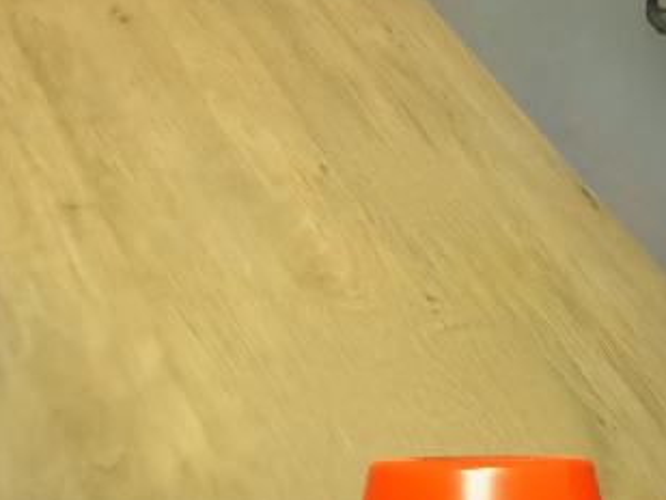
| true distance the spot at pixel <87, 11> to the spot at pixel <509, 298> | 36 cm |
| the spot at pixel <240, 229> depth from viewpoint | 50 cm |
| depth to the spot at pixel <100, 496> | 36 cm |
| sensor-to-spot at pixel <399, 154> distance | 62 cm |
| viewer distance to the spot at pixel <87, 11> | 60 cm |
| camera range to the spot at pixel <613, 447> | 49 cm |
